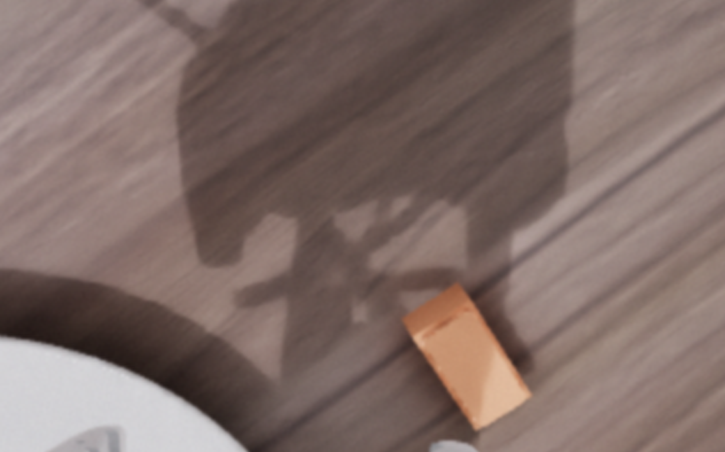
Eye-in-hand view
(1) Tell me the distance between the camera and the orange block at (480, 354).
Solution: 26.2cm from the camera.
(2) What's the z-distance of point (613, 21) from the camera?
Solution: 25.2cm.
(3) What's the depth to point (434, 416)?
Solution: 28.0cm or so.
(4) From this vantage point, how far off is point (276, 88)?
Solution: The depth is 24.0cm.
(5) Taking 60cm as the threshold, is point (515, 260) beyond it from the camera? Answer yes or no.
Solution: no
